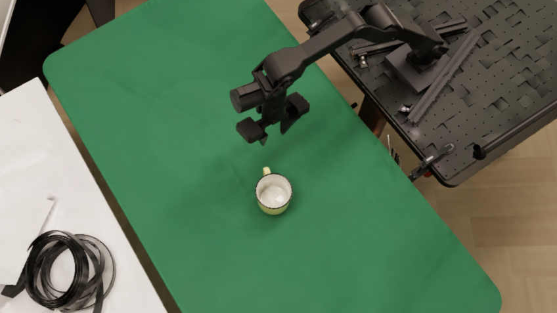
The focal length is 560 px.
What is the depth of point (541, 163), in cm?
226.0
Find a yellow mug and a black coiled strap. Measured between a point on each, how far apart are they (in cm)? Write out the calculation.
Yellow mug: at (272, 199), depth ≈ 150.6 cm
Black coiled strap: at (73, 296), depth ≈ 140.2 cm
Difference across the image ≈ 55.9 cm
Depth difference = 150.6 - 140.2 = 10.4 cm
Straight-line distance = √(difference across the image² + depth difference²) = √(55.9² + 10.4²) = 56.9 cm
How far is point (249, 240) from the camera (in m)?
1.481
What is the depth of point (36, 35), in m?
2.371
